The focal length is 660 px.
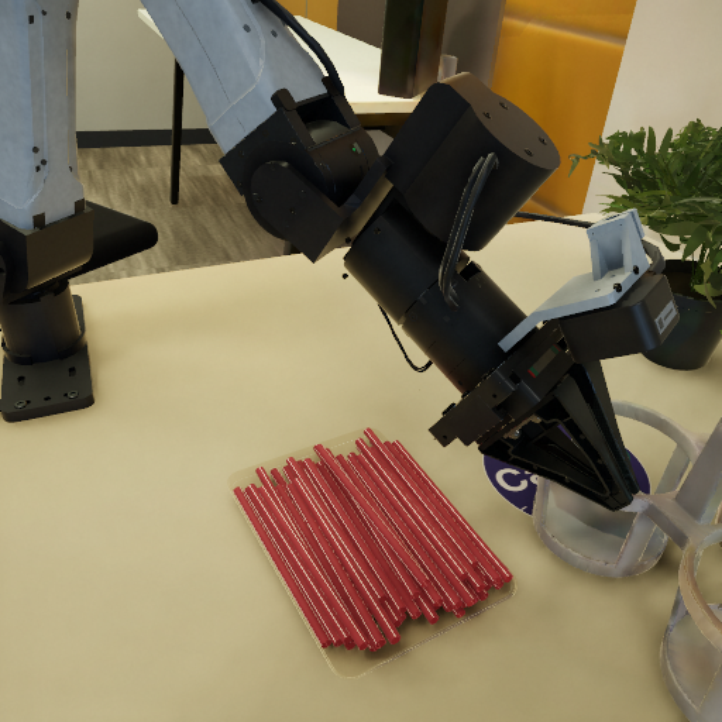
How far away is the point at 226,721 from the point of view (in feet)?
1.07

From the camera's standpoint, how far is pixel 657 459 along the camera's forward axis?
50.1 centimetres

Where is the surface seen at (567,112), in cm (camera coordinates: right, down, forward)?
(52.8, -63.6, 167.6)

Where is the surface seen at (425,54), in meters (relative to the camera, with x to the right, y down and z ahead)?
(0.153, -0.730, 1.562)

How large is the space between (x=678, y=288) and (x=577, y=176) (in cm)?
119.3

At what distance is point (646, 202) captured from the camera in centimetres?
58.4

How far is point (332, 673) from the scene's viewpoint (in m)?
0.35

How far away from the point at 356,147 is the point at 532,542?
0.27 metres

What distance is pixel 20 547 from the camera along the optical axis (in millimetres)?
415

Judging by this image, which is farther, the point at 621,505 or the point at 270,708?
the point at 621,505

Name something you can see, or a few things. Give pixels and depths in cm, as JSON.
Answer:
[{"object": "red striped straw", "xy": [449, 519], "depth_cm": 41.8}]

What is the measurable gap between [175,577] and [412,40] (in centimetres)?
140.0

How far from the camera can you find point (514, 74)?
1.84 m

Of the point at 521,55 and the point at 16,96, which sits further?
the point at 521,55

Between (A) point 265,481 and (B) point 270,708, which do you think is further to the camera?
(A) point 265,481

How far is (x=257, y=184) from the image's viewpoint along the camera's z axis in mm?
359

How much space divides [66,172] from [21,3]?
12.2 cm

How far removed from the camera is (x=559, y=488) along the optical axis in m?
0.46
